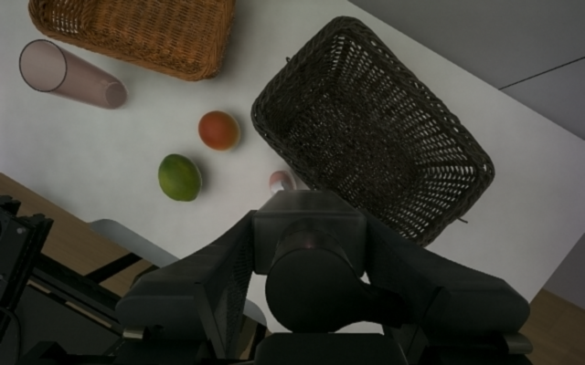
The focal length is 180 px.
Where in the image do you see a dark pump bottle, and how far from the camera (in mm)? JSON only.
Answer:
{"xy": [313, 241], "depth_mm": 64}

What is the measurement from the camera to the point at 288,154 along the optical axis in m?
0.24

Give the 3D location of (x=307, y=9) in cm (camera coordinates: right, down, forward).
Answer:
(2.7, -30.5, 32.3)

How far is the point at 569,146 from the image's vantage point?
32.1 centimetres

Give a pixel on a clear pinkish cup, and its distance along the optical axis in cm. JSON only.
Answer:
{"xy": [37, 70], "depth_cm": 26.6}

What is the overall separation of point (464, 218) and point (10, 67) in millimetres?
908

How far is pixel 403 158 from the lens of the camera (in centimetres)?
31.8

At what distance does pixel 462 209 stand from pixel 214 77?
43.8cm

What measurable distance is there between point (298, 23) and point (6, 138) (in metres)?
0.61

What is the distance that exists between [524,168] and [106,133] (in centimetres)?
77.6

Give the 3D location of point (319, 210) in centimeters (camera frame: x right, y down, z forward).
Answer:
(1.5, 1.5, 10.1)

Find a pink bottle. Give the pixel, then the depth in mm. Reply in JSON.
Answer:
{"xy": [273, 177], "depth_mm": 254}

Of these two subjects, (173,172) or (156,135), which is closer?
(173,172)

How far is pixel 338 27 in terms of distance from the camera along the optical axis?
0.751 feet

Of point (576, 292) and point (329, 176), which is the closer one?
point (329, 176)

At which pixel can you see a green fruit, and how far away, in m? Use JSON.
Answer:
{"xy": [186, 187], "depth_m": 0.298}

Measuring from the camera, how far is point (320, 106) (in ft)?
1.05

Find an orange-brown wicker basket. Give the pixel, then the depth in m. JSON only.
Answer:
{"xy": [44, 17], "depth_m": 0.283}

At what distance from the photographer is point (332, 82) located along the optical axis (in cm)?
31.4

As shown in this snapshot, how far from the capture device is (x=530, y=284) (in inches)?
13.44

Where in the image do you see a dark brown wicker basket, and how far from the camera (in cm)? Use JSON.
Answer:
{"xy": [279, 98], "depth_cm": 26.4}

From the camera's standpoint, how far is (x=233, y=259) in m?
0.08

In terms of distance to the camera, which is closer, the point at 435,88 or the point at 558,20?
the point at 558,20
